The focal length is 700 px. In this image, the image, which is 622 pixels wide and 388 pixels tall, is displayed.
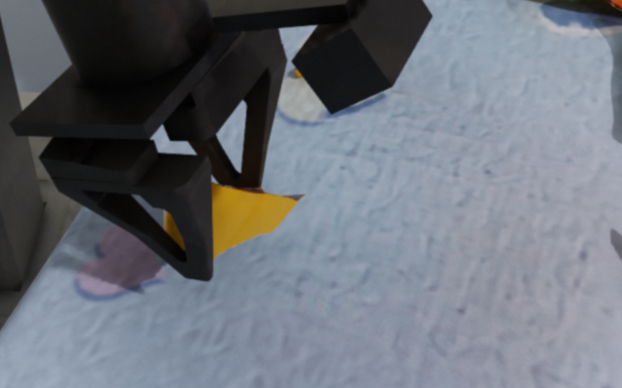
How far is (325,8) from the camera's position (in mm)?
224

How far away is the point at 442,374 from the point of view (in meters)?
0.340

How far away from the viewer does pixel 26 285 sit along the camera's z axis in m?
0.664

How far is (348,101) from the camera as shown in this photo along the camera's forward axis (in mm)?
230

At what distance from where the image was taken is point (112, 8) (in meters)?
0.234

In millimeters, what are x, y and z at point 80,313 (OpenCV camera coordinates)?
(-114, 59, 335)

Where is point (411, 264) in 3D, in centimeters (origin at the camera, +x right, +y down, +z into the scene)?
(5.1, 3.8, 38.3)

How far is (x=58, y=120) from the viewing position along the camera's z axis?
24.4cm

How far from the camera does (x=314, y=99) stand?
1.541ft

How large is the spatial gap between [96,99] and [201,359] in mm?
140

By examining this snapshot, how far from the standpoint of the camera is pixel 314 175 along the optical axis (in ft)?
1.380

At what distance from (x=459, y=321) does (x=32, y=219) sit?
1.594 feet

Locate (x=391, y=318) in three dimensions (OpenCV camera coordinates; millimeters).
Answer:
(39, 62, 358)

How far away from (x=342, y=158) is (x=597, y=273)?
0.487 ft

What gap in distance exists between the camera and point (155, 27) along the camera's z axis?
9.58 inches

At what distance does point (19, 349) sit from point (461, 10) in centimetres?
39.9
